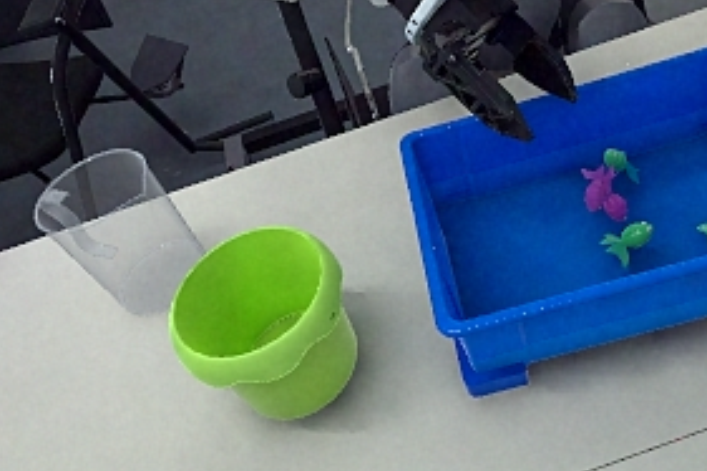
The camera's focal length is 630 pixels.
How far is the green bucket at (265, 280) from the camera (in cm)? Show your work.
Real span ≈ 13.3 cm
Edge pixels: (188, 269), (354, 362)
Span in the image = √((354 − 188)² + (362 − 269)²) = 190 px
Distance = focal length × real span ÷ span in the image = 630 × 13.3 ÷ 190 = 44.1 cm
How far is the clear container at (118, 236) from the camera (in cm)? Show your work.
Real span ≈ 8.8 cm
Edge pixels: (86, 271), (163, 188)
Span in the image = √((163 − 86)² + (271 − 188)²) = 113 px
Distance = focal length × real span ÷ span in the image = 630 × 8.8 ÷ 113 = 49.1 cm
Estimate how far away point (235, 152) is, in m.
1.80
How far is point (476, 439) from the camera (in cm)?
40.6
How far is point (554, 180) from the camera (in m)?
0.54
